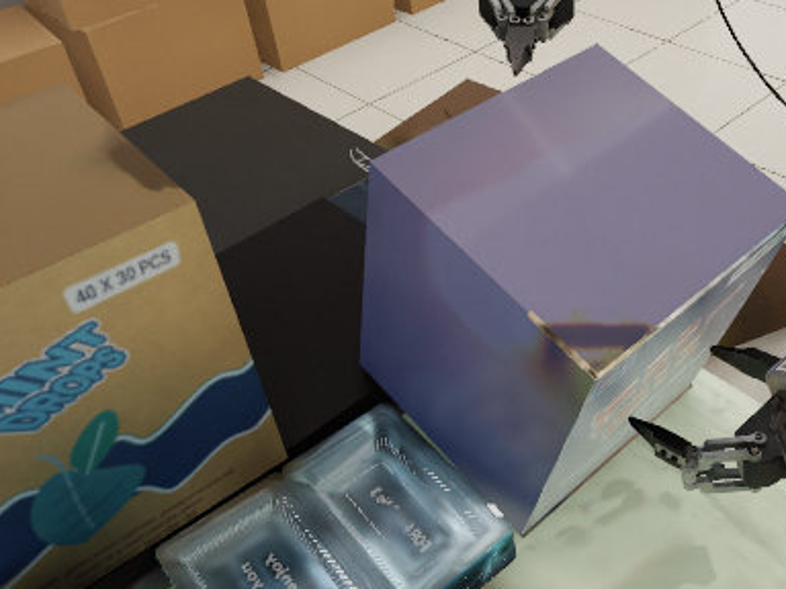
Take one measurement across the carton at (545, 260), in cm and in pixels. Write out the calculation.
True span ~ 35.1 cm
Edges: (395, 400), (696, 120)
Span in pixels = sqrt((696 - 395)**2 + (400 - 120)**2) = 411 px
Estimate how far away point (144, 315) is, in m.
0.592
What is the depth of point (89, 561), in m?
0.661
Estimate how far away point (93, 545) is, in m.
0.656
